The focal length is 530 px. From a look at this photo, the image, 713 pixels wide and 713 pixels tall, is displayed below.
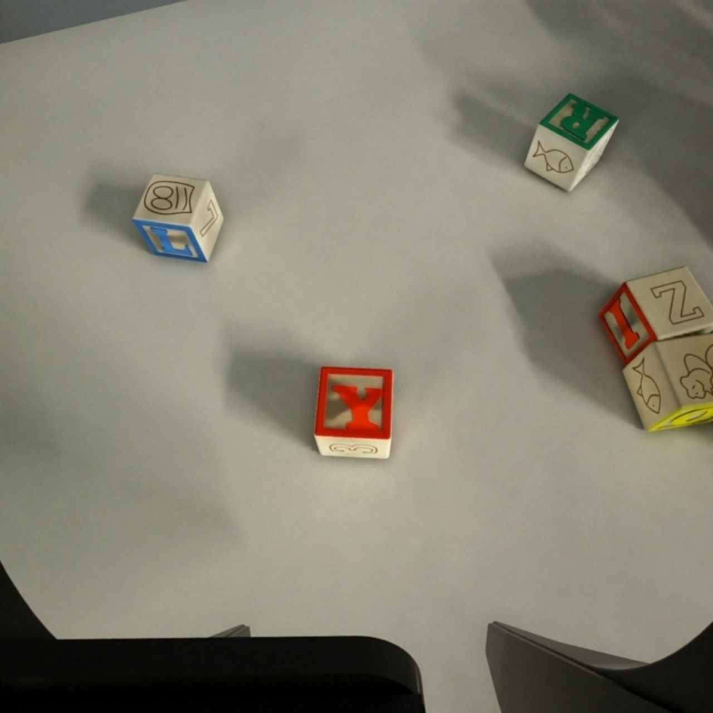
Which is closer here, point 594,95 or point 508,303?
point 508,303

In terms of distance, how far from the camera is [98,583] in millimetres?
213

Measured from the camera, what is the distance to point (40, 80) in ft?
1.114

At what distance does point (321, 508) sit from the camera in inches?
8.78

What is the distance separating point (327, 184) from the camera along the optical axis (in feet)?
0.975

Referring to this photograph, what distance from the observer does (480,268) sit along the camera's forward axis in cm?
27.1

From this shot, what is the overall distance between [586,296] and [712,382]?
7.2 cm

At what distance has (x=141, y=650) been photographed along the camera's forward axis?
0.125ft

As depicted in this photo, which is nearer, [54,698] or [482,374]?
[54,698]

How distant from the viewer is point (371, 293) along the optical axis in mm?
267

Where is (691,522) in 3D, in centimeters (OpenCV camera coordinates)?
(13.8, 6.8, 21.7)

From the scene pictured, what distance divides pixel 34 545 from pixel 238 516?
8.5 centimetres

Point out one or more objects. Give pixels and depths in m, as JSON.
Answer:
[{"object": "letter block", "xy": [165, 219], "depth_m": 0.251}]

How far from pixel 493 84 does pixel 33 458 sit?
1.073 ft

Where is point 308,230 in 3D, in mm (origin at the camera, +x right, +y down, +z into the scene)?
(-26, -68, 284)

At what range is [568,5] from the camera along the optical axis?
358 millimetres

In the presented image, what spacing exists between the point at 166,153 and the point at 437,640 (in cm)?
29.0

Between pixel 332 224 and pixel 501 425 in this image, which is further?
pixel 332 224
